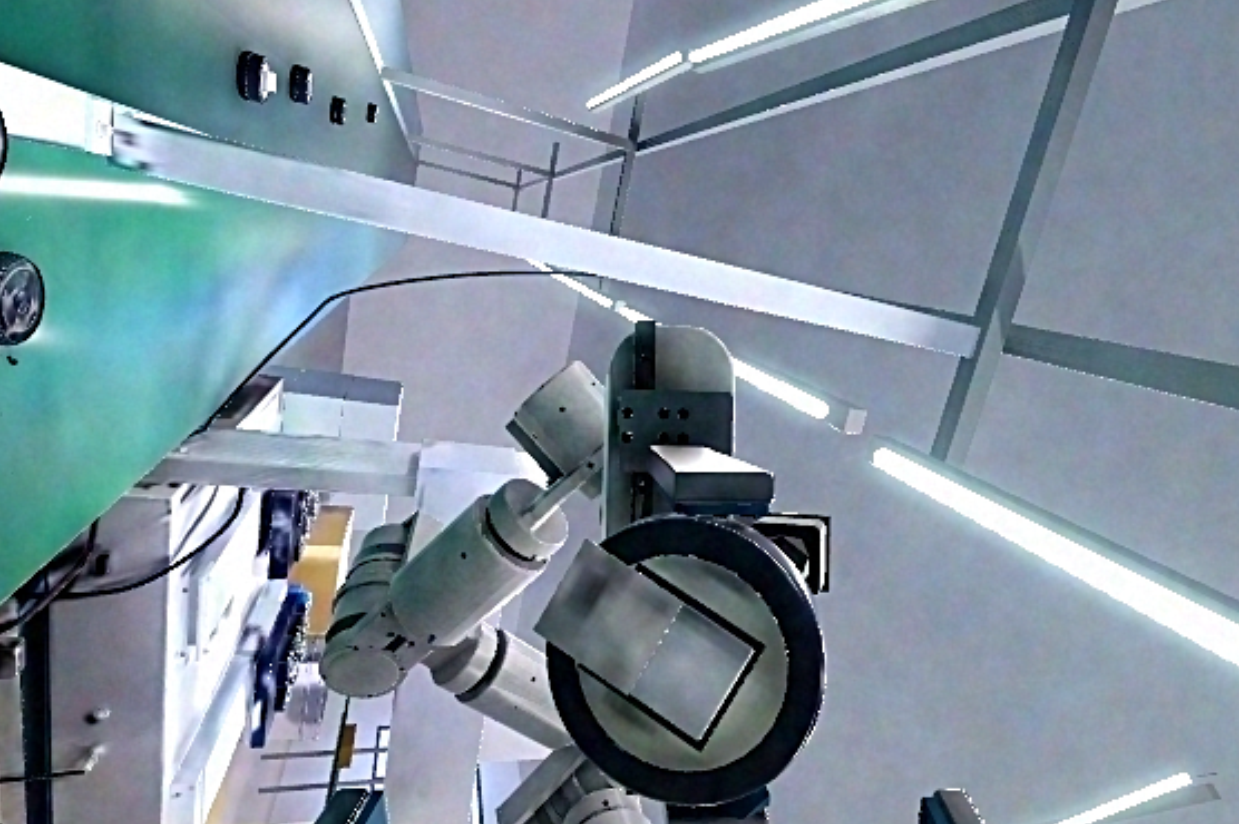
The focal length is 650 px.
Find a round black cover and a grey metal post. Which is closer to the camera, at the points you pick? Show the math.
Round black cover: at (3, 290), depth ≈ 37.2 cm
Grey metal post: at (210, 157), depth ≈ 50.2 cm
Comparison: 37.2 < 50.2
Closer: round black cover
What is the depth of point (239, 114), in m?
0.792
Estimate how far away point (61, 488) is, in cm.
48.7
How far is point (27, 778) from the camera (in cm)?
73.1
